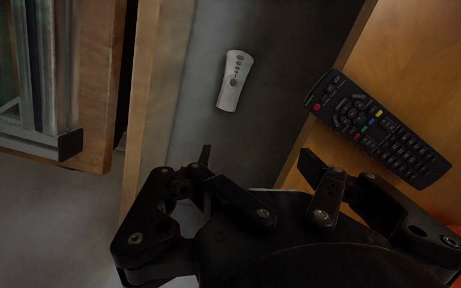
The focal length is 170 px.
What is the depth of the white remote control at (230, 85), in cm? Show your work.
Physical size ≈ 13.1 cm
Edge pixels: (222, 109), (242, 51)
Apparent size = √((242 − 222)² + (109 − 51)²) = 61 px
Distance from the camera = focal length × physical size / apparent size = 170 × 13.1 / 61 = 36.5 cm
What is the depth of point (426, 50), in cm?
18.7
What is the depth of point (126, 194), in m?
0.319
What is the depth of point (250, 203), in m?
0.078
